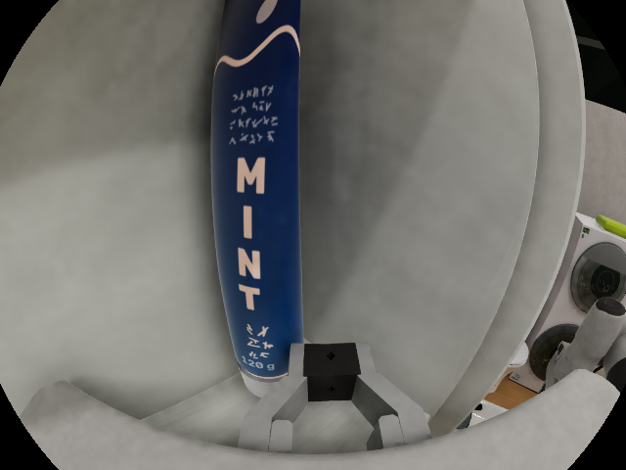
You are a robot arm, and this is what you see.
The image puts point (515, 366) at a depth of 97.3 cm.
From where the picture was taken, point (172, 194) is about 7.3 cm away.
Point (149, 59) lies at roughly 5.0 cm from the camera.
